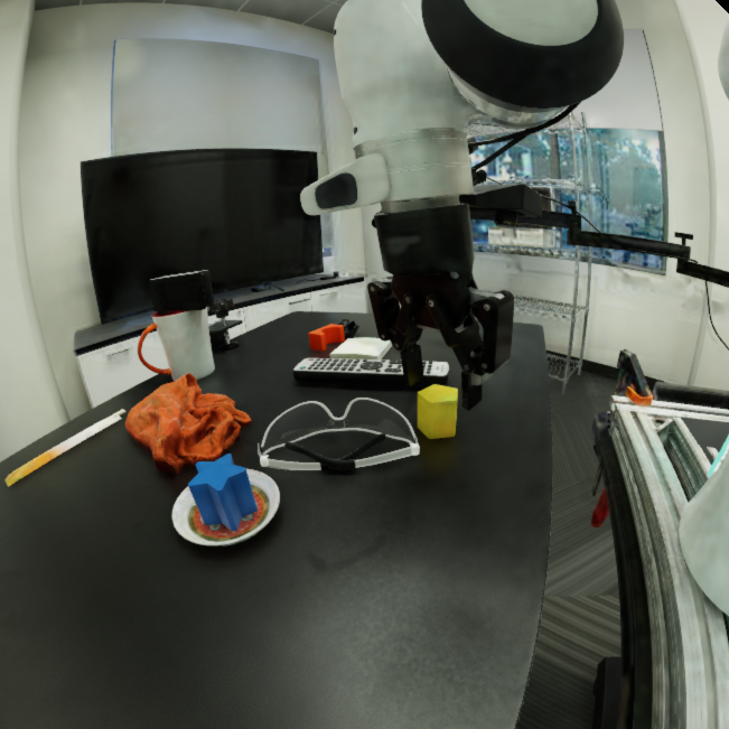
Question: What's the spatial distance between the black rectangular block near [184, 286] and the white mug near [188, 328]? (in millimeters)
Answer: About 64 millimetres

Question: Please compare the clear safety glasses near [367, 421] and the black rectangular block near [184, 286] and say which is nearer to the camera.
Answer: The clear safety glasses

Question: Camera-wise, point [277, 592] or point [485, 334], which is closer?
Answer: Point [277, 592]

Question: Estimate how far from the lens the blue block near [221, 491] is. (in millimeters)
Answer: About 215 millimetres

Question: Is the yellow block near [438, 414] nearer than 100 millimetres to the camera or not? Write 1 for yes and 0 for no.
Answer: 0

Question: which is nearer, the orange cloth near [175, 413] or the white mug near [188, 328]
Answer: The orange cloth

